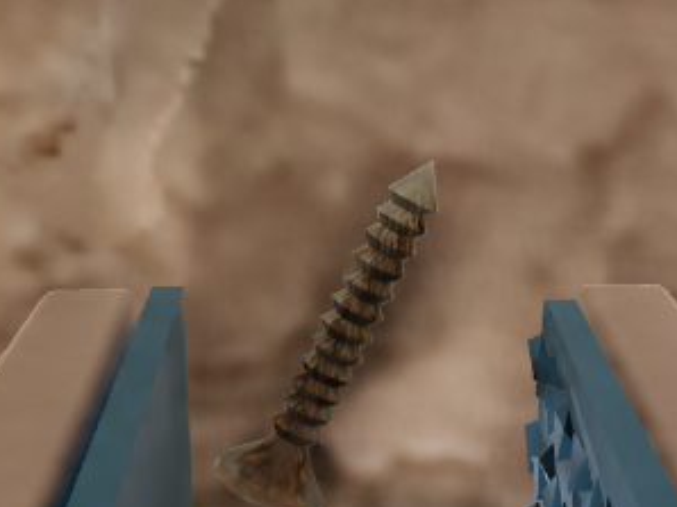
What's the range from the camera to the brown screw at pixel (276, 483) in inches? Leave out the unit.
4
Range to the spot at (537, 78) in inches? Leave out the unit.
4
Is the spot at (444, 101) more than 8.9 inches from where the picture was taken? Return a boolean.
False
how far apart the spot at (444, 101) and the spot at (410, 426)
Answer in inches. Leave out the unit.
1
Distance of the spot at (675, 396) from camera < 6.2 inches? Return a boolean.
True
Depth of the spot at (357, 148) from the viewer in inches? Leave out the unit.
4
